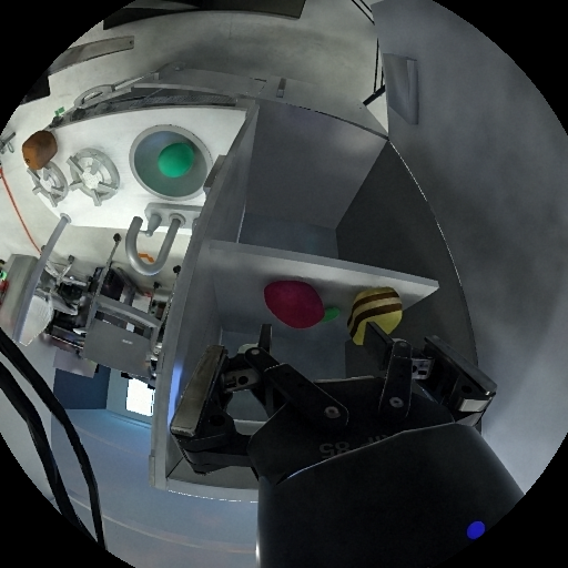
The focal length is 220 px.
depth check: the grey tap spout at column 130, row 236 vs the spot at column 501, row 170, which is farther The grey tap spout at column 130, row 236
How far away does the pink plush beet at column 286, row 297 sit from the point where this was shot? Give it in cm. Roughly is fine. ~18 centimetres
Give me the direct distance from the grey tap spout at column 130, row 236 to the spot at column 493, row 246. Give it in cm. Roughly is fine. ~43 centimetres
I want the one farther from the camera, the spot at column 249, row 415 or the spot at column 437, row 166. The spot at column 249, row 415
